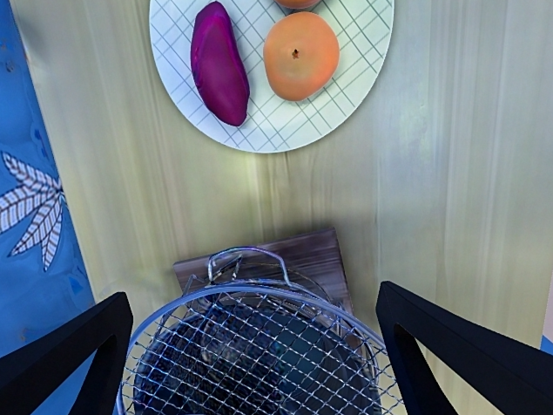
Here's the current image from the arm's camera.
Which lies at the greater depth: the spot at pixel x=542, y=207 or the purple sweet potato at x=212, y=51?
The spot at pixel x=542, y=207.
From the camera, how far is the orange at x=296, y=70? No need to be exact.
32 cm.
What's the depth to the spot at pixel x=348, y=411? No need to be exact.
32 cm.
i need the depth for the spot at pixel x=231, y=145
No need to be exact.
38 cm.
Taking 100 cm as the threshold, is the spot at pixel x=106, y=136 beyond it from the camera? (yes/no)
No.
Could you tell me how far apart the orange at x=296, y=70 and the spot at pixel x=15, y=409 really are? No need to be exact.
32 cm.
